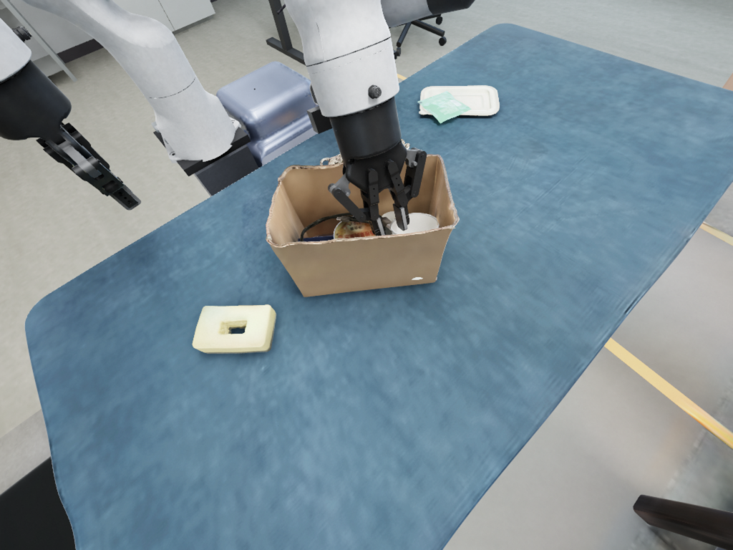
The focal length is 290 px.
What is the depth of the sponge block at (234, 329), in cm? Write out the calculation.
Real size ≈ 11.6 cm
Edges: (195, 329), (274, 329)
Apparent size = 274 - 195 = 79 px
Depth = focal length × real size / apparent size = 290 × 11.6 / 79 = 42.6 cm
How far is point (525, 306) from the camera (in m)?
0.46
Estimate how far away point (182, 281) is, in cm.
53.9
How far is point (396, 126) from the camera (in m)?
0.32
